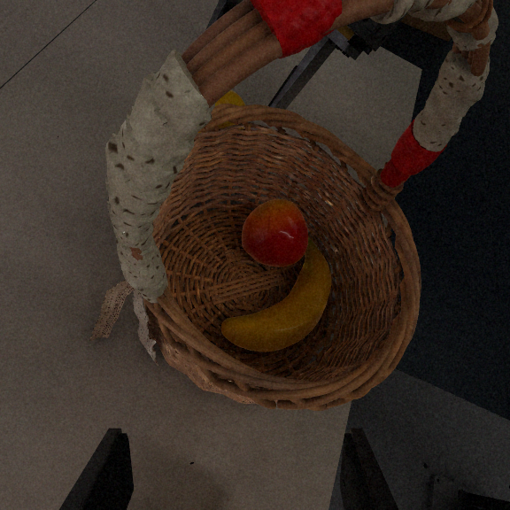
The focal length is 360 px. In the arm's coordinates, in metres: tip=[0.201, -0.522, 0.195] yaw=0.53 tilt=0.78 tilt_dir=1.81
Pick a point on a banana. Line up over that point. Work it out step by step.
Banana: at (277, 324)
Spot straight below the gripper: (187, 440)
Gap right in the image ≈ 0.057 m
Gap up in the image ≈ 0.080 m
Image right, in the arm's axes = (cos(yaw), sin(yaw)) = (cos(0.53), sin(0.53)) = (0.863, 0.506)
Image up, in the arm's axes = (-sin(yaw), cos(yaw)) = (-0.506, 0.863)
Move = gap right · image right + gap up · image up = 0.057 · (0.863, 0.506) + 0.080 · (-0.506, 0.863) = (0.009, 0.098) m
Target = tip + move = (0.201, -0.522) + (0.009, 0.098) = (0.210, -0.424) m
Distance to move = √(0.009² + 0.098²) = 0.098 m
Lined up to begin with (within 0.02 m)? 0.098 ≥ 0.02, so no
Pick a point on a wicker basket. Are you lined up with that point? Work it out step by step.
Wicker basket: at (150, 137)
Spot straight below the gripper: (187, 440)
Gap right in the image ≈ -0.039 m
Gap up in the image ≈ 0.081 m
Image right, in the arm's axes = (cos(yaw), sin(yaw)) = (cos(0.53), sin(0.53)) = (0.863, 0.506)
Image up, in the arm's axes = (-sin(yaw), cos(yaw)) = (-0.506, 0.863)
Move = gap right · image right + gap up · image up = -0.039 · (0.863, 0.506) + 0.081 · (-0.506, 0.863) = (-0.075, 0.050) m
Target = tip + move = (0.201, -0.522) + (-0.075, 0.050) = (0.126, -0.472) m
Distance to move = √((-0.075)² + 0.050²) = 0.090 m
Lined up (within 0.02 m)? 0.090 ≥ 0.02, so no
